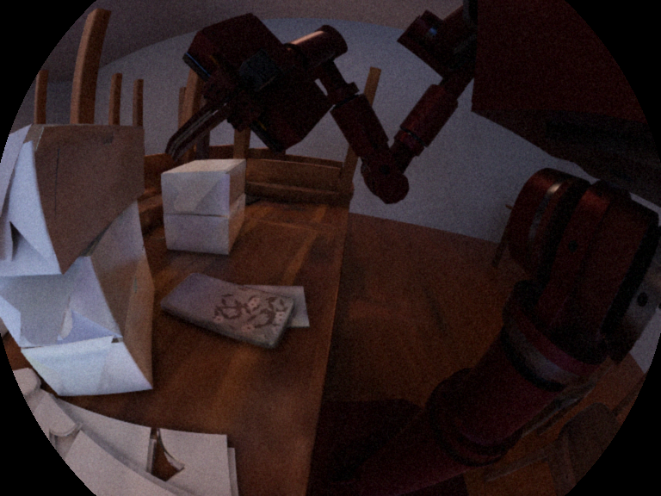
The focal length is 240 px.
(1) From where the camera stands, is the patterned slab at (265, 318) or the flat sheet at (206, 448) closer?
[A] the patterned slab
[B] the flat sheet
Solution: B
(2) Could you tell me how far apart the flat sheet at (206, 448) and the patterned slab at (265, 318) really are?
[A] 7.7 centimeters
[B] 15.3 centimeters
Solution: B
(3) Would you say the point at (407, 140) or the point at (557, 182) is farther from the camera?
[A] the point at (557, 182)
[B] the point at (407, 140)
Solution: B
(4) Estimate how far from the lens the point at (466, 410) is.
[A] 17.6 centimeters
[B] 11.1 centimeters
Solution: A
